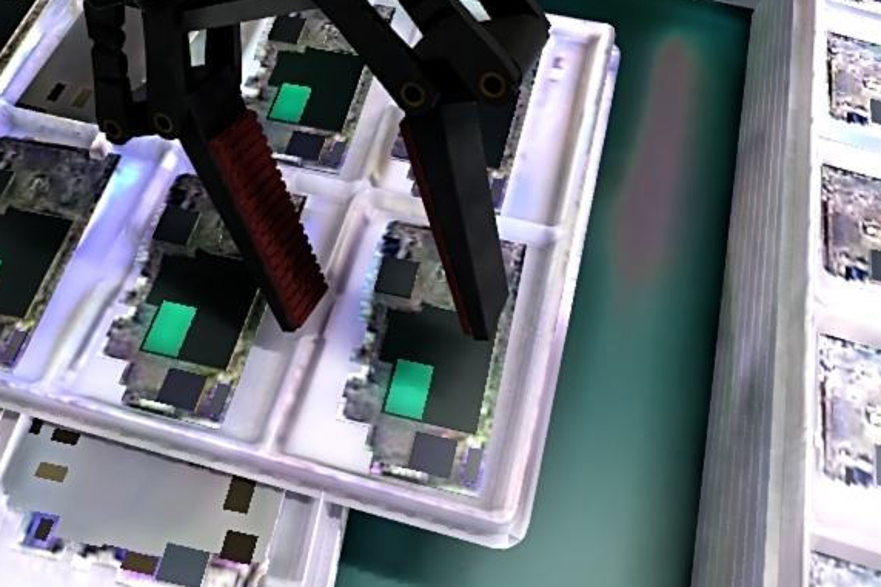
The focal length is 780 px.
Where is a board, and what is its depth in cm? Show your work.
Pixel: (147, 506)
Edges: (7, 481), (267, 555)
Size in the image = √((267 − 7)² + (555 − 481)²) = 270 px
Real size ≈ 9.2 cm
Distance from the camera = focal length × real size ÷ size in the image = 780 × 9.2 ÷ 270 = 26.6 cm
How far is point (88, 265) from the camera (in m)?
0.29
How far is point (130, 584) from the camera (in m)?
0.24
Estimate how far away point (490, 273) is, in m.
0.22
